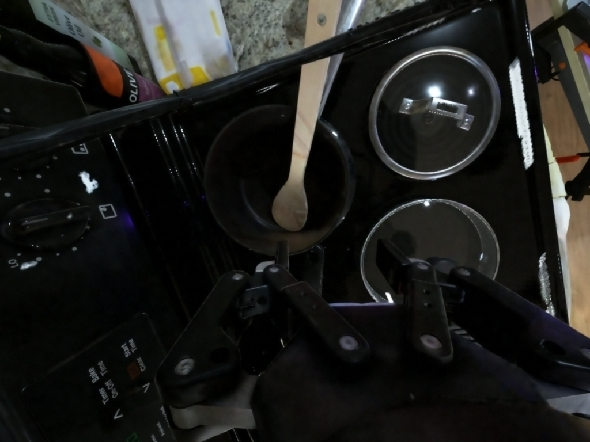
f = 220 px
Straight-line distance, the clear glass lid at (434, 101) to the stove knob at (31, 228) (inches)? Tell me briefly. They're about 16.9 in apart.
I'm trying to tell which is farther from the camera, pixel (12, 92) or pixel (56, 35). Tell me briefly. Probably pixel (56, 35).
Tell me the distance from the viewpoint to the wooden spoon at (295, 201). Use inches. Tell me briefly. I'd say 13.2 in.
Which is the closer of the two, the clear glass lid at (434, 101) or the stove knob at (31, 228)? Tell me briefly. Looks like the stove knob.
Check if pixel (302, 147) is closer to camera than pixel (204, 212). yes
